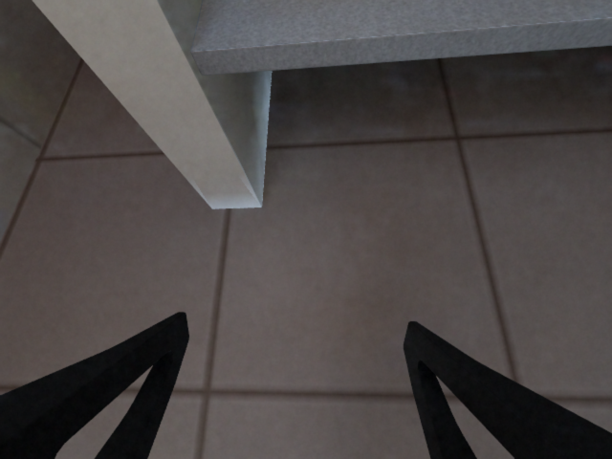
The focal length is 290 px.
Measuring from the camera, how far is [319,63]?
0.861ft

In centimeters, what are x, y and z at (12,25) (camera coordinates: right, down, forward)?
(-57.0, -39.7, 56.4)

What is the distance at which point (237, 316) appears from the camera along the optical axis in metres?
0.444

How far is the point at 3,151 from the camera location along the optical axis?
54.1cm

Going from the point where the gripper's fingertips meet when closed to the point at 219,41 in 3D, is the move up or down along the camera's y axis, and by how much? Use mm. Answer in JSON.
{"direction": "up", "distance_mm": 206}

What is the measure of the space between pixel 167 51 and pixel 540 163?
0.578 metres

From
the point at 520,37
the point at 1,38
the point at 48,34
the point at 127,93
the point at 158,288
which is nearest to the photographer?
the point at 520,37

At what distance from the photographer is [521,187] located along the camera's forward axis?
1.586ft

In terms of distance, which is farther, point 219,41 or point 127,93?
point 127,93

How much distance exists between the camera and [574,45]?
245 mm

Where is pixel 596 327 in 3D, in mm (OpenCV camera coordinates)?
(396, 134, 396)

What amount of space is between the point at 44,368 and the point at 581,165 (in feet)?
3.016

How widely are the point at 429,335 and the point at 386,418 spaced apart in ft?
1.152

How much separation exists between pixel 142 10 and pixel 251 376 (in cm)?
42.0

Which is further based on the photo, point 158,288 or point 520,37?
point 158,288

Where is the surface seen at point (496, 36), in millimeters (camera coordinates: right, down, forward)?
(157, -159, 239)

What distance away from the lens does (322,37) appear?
0.245 meters

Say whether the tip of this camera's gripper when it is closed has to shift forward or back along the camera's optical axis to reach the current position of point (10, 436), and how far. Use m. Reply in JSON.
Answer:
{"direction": "back", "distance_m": 0.070}

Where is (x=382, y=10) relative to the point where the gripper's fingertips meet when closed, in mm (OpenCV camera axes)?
(70, -230, 132)

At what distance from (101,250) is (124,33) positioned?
0.400 metres

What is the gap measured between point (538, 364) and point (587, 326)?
9.0cm

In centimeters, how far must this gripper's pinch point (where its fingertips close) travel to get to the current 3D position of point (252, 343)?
34.1

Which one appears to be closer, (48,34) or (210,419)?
(210,419)

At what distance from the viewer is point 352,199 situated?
0.503 metres

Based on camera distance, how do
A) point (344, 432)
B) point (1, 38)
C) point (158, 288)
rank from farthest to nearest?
point (1, 38) > point (158, 288) > point (344, 432)

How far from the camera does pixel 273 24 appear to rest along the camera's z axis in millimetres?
257

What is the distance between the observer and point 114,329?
453mm
